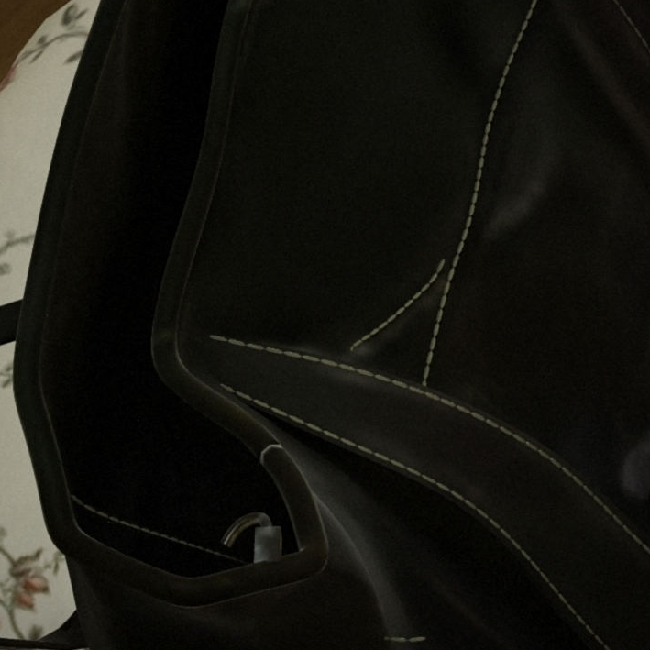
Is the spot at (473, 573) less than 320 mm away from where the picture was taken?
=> No
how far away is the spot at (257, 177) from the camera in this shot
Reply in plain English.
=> It's roughly 656 mm from the lens.
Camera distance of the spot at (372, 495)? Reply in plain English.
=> It's roughly 630 mm from the lens.
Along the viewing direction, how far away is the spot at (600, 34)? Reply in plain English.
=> Depth: 773 mm.
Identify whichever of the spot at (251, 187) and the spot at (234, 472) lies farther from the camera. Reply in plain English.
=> The spot at (234, 472) is deeper.
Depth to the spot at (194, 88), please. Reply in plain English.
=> Close to 729 mm.
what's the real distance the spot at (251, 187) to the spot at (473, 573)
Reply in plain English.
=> My estimate is 111 mm.
